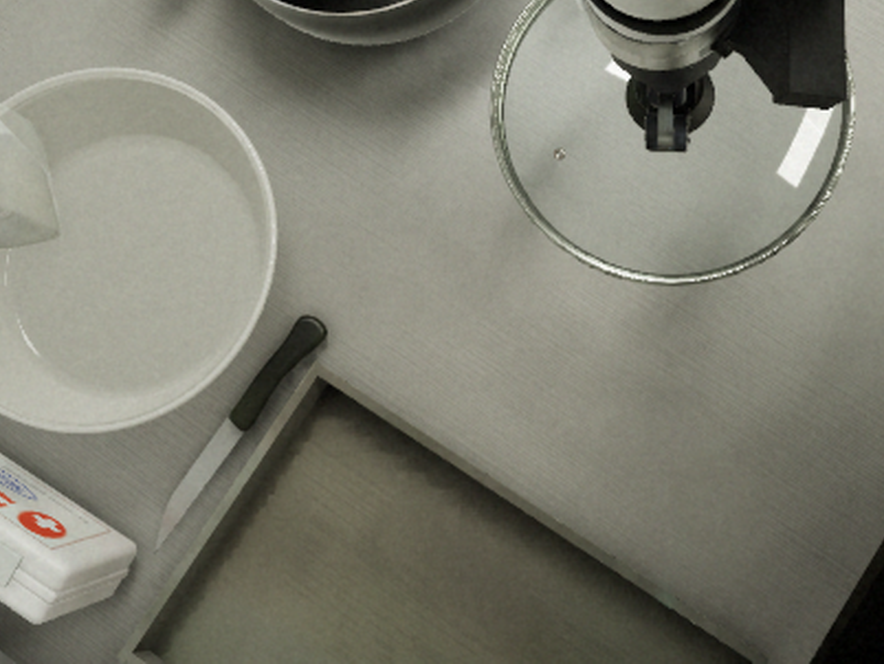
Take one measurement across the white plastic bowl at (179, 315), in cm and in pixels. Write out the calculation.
True span ≈ 26.7 cm
Edges: (5, 415), (200, 92)
Span in pixels = √((200 − 5)² + (415 − 92)²) = 377 px
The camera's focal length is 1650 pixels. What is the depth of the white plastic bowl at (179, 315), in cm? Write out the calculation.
Depth = focal length × true span / span in pixels = 1650 × 26.7 / 377 = 116.9 cm
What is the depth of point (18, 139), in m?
1.246
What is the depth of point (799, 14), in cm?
91.3
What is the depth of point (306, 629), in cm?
117.6
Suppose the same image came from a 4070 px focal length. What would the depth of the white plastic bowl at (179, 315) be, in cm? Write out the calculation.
Depth = focal length × true span / span in pixels = 4070 × 26.7 / 377 = 288.2 cm
